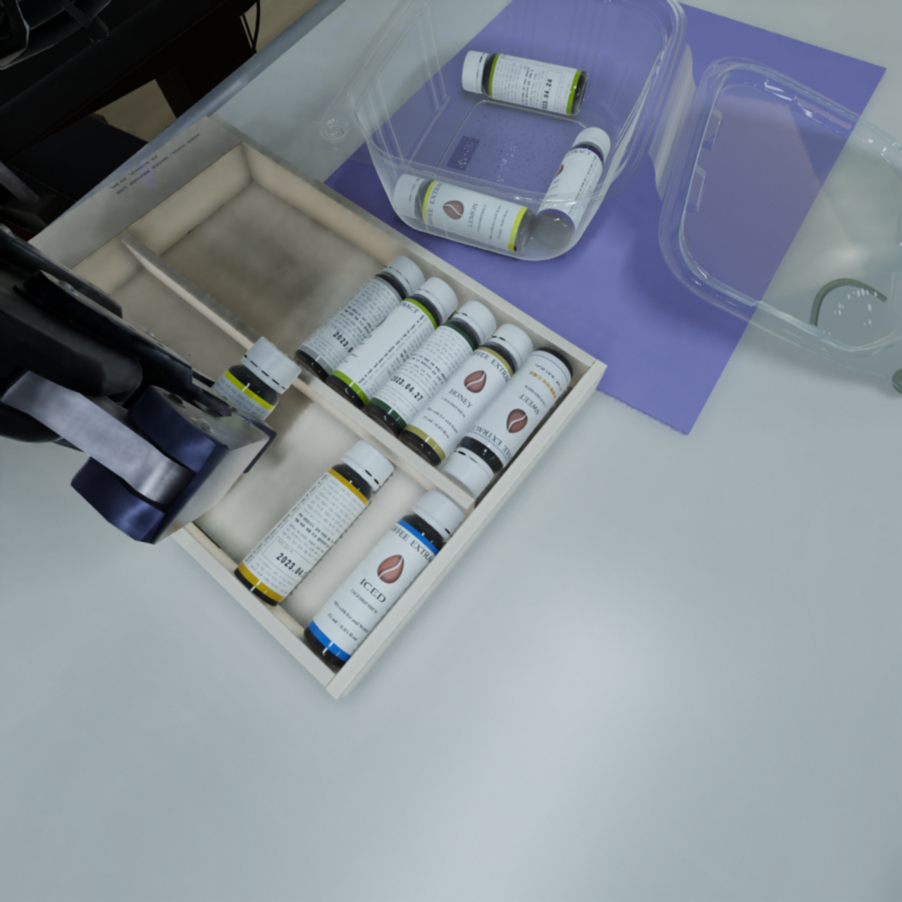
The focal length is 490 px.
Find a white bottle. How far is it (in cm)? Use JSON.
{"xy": [559, 96], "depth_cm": 30.8}
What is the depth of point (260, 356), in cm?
19.5
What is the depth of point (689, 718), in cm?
19.6
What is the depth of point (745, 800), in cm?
18.5
